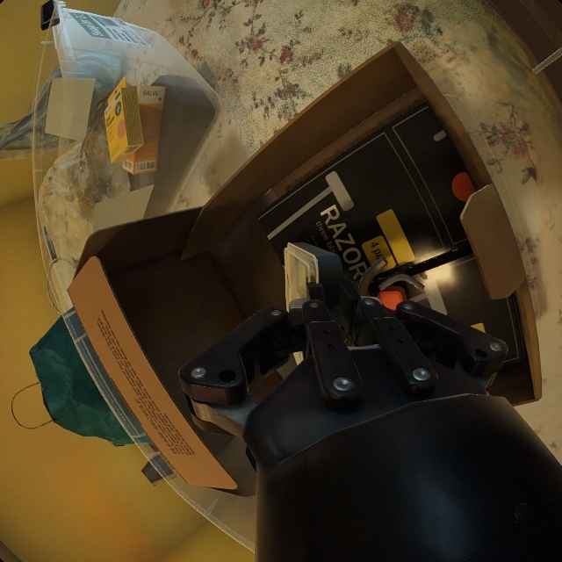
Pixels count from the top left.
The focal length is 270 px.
1. If I'm looking through this camera, how far away is pixel (382, 291)?
[A] 35.7 centimetres
[B] 21.2 centimetres
B
2. Quick one: depth of pixel (438, 179)?
[A] 27.6 centimetres
[B] 16.5 centimetres
B
3. I want to know how far pixel (443, 454) is from the camera.
[A] 7.1 centimetres
[B] 1.9 centimetres
[C] 2.9 centimetres
[D] 4.6 centimetres
C
